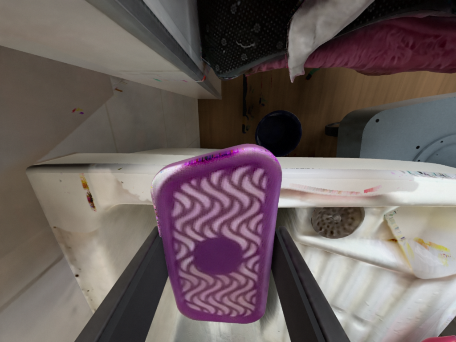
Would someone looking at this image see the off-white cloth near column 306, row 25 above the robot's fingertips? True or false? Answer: true
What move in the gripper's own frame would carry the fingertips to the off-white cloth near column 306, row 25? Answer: right by 9.5 centimeters, up by 16.8 centimeters, forward by 15.9 centimeters
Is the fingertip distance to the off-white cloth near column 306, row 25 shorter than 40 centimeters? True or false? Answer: true
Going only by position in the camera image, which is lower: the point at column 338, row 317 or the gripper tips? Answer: the point at column 338, row 317
